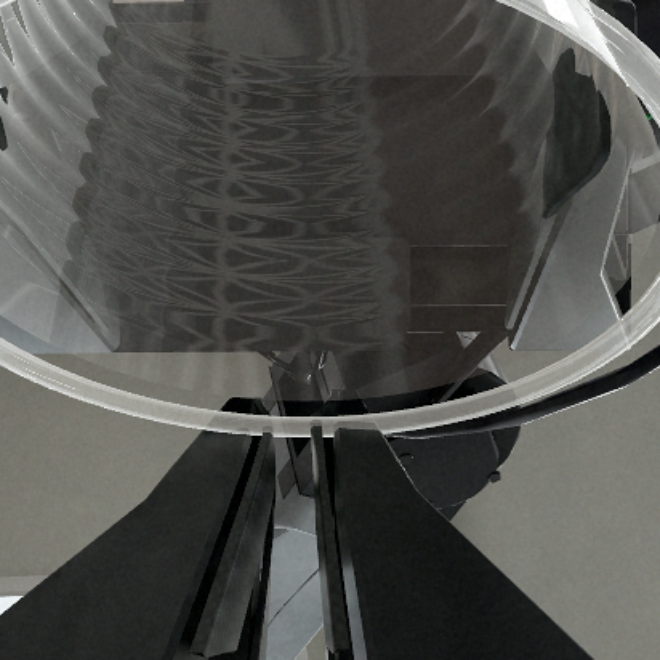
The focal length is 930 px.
How far does the camera sit from the spot at 414,561 in cm? Format: JSON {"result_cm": 7.8}
Looking at this photo, what's the depth of the clear plastic cup at pixel 359,114 in cm? Format: JSON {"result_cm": 12.5}
Estimate depth: the spot at 277,414. Report lengths in cm. Format: JSON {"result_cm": 32.4}
